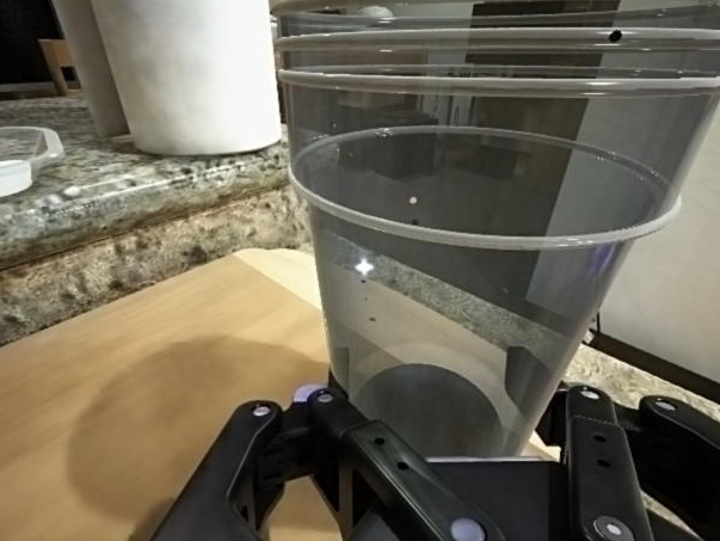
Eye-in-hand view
[INFO] the clear plastic tray near (6, 163) depth value: 28.2 centimeters
[INFO] closer: point (718, 504) or point (71, 389): point (718, 504)
[INFO] point (408, 502) camera range: 7.1 centimeters
[INFO] depth order point (0, 430) vs point (162, 137) - farther: point (162, 137)
[INFO] measured depth of point (674, 333): 126.7 centimeters
[INFO] point (154, 401) z-depth: 19.9 centimeters
[INFO] the clear plastic tray near (6, 163) to point (408, 502) dist: 37.7 centimeters
